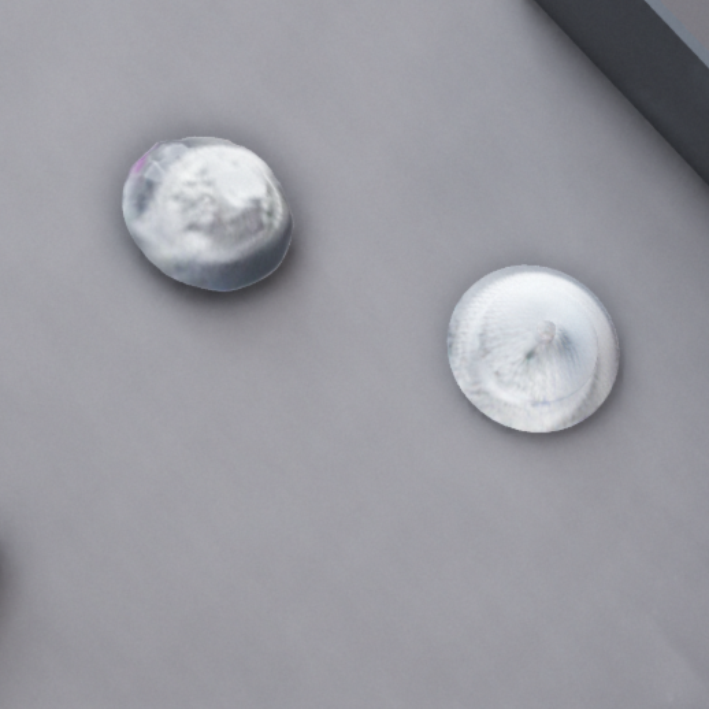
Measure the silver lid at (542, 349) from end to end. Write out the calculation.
Real size ≈ 3.0 cm
Edges: (447, 349), (618, 349)
Apparent size = 618 - 447 = 171 px
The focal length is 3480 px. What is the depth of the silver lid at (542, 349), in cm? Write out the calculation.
Depth = focal length × real size / apparent size = 3480 × 3.0 / 171 = 61.1 cm
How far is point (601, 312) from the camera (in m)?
0.603
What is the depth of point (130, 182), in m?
0.596
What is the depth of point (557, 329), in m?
0.595
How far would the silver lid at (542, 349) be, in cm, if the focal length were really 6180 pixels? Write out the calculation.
Depth = focal length × real size / apparent size = 6180 × 3.0 / 171 = 108.4 cm
